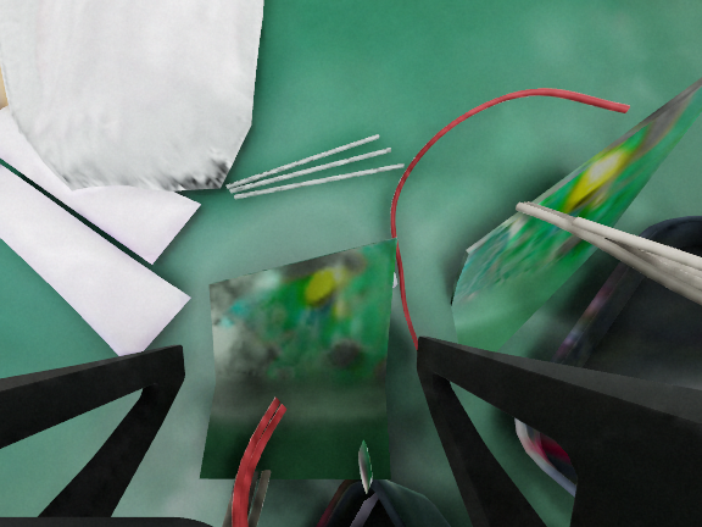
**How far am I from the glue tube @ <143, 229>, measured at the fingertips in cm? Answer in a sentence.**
The Euclidean distance from the gripper fingertips to the glue tube @ <143, 229> is 9.2 centimeters.

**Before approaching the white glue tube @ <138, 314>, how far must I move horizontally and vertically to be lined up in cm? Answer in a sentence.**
The lateral and vertical move bringing the gripper in line with the white glue tube @ <138, 314> is 7.5 centimeters left and 0.9 centimeters up.

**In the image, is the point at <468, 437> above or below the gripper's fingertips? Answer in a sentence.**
In the image, the point at <468, 437> is below the gripper's fingertips.

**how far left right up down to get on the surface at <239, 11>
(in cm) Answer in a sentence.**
Centering the claw on the surface at <239, 11> means moving it 3.7 centimeters left and 15.9 centimeters up.

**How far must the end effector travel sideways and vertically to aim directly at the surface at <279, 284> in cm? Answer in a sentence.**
Lining up the fingers on the surface at <279, 284> means moving them 1.2 centimeters left and 2.2 centimeters up.

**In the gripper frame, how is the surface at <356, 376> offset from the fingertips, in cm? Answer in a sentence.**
The fingertips will meet the surface at <356, 376> after a gripper-frame move of 2.4 centimeters right, 2.1 centimeters down and 1.8 centimeters forward.

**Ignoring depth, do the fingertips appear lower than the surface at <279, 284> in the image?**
Yes.

